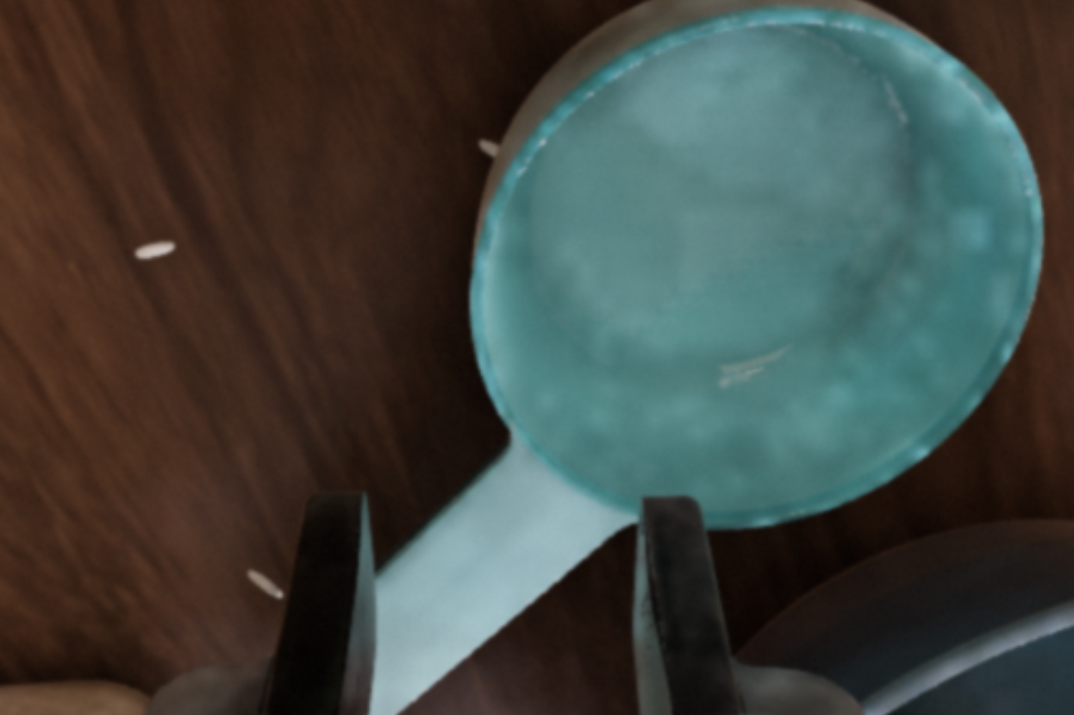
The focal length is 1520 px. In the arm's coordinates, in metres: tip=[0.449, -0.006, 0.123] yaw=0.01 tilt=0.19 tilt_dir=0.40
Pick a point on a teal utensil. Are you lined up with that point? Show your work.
Teal utensil: pixel (655, 201)
Where the gripper would land: (415, 293)
Gap right in the picture ≈ 0.038 m
Gap up in the picture ≈ 0.016 m
Picture right, in the arm's axes = (cos(yaw), sin(yaw)) = (cos(0.01), sin(0.01)) = (1.000, 0.010)
Picture up, in the arm's axes = (-sin(yaw), cos(yaw)) = (-0.010, 1.000)
Move = gap right · picture right + gap up · picture up = 0.038 · (1.000, 0.010) + 0.016 · (-0.010, 1.000) = (0.038, 0.016) m
Target = tip + move = (0.449, -0.006) + (0.038, 0.016) = (0.487, 0.010) m
Length of the move = √(0.038² + 0.016²) = 0.041 m
Lined up (within 0.02 m)? 0.041 ≥ 0.02, so no
